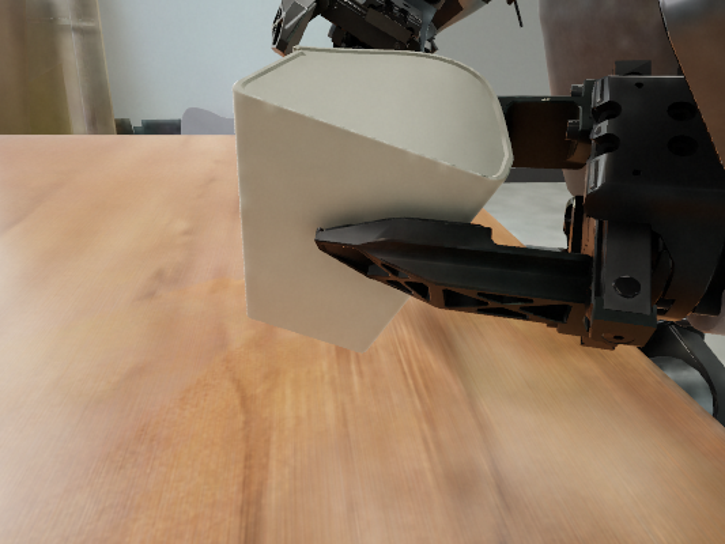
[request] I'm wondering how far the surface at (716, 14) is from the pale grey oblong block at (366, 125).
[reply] 6.7cm
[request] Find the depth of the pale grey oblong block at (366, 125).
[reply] 11.5cm
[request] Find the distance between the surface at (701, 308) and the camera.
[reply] 11.8cm
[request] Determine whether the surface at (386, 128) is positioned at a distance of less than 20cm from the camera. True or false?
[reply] True
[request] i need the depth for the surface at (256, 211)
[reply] 15.6cm
